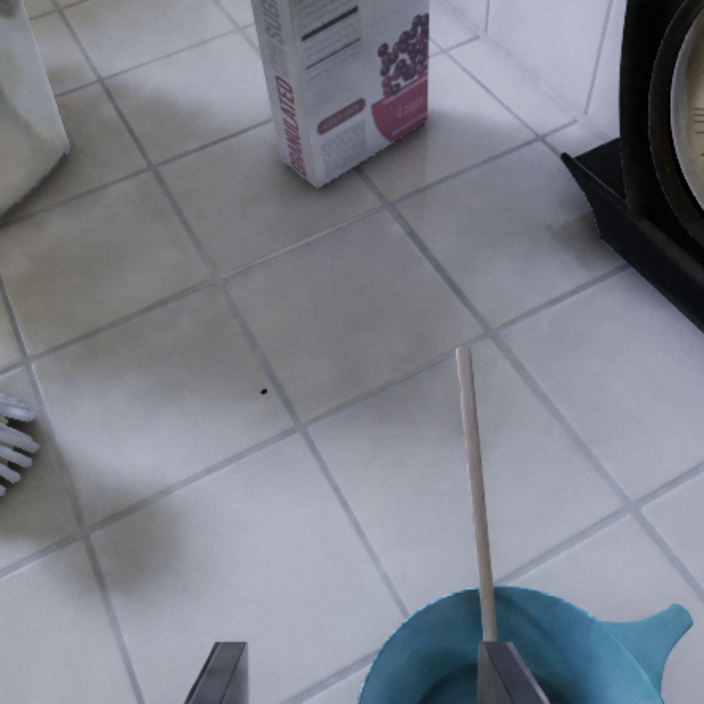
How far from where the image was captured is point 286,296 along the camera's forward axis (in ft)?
1.306

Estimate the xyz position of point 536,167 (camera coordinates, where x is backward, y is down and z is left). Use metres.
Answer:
(-0.442, -0.112, -0.113)

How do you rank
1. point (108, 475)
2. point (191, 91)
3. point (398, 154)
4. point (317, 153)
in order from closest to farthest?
1. point (108, 475)
2. point (317, 153)
3. point (398, 154)
4. point (191, 91)

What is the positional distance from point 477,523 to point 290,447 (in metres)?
0.134

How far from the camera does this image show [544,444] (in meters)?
0.334

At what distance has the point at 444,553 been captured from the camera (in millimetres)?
307

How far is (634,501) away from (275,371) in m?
0.184

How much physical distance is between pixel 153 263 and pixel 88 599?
0.644ft

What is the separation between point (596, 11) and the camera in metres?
0.415

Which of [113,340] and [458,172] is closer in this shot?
[113,340]

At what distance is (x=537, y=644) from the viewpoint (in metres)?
0.254

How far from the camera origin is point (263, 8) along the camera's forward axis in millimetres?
373

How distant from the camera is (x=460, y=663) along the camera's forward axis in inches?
10.59

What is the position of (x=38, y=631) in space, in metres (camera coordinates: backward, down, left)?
(-0.301, 0.120, 0.135)

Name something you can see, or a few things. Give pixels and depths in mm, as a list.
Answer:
- thin rod (471, 421): 230 mm
- box (372, 30): 394 mm

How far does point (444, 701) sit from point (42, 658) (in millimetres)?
168

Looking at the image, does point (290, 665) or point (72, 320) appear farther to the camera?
point (72, 320)

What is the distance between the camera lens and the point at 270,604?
0.300 metres
